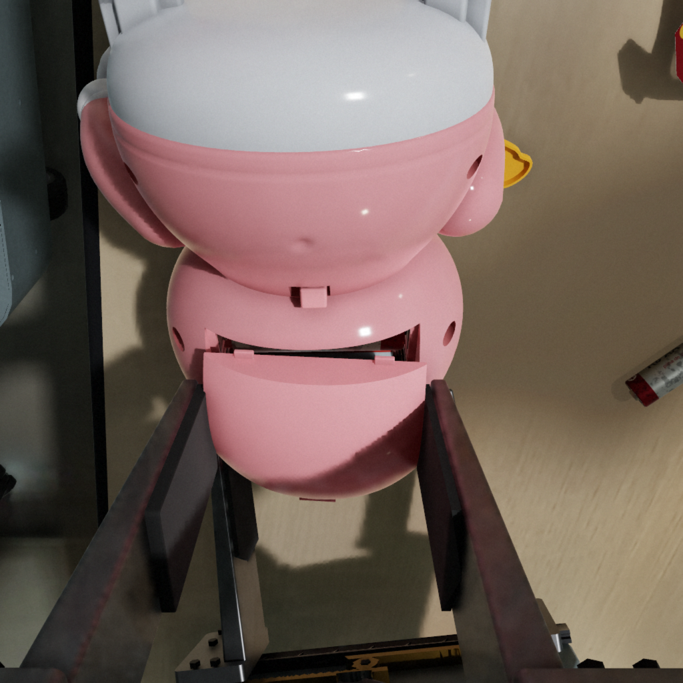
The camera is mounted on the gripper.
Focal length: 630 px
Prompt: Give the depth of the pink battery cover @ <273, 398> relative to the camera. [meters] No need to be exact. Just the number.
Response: 0.16

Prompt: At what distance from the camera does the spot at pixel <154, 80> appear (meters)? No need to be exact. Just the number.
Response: 0.11

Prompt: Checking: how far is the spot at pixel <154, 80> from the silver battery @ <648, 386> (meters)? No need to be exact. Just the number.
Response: 0.24

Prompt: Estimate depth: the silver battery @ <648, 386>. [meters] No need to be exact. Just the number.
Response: 0.27

